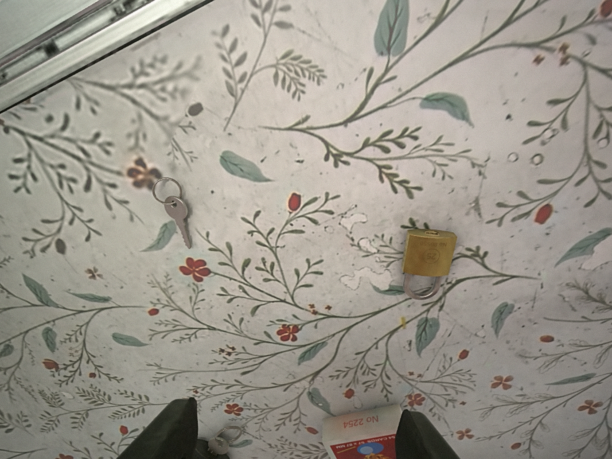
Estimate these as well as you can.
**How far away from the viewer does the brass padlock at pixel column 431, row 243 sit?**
~0.175 metres.

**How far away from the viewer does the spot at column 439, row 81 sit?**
~0.157 metres.

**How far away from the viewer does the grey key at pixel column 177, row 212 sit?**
~0.190 metres.

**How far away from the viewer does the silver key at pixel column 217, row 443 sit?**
~0.260 metres.

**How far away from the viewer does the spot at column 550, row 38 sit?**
~0.147 metres.

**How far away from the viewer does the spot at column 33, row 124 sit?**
~0.181 metres.

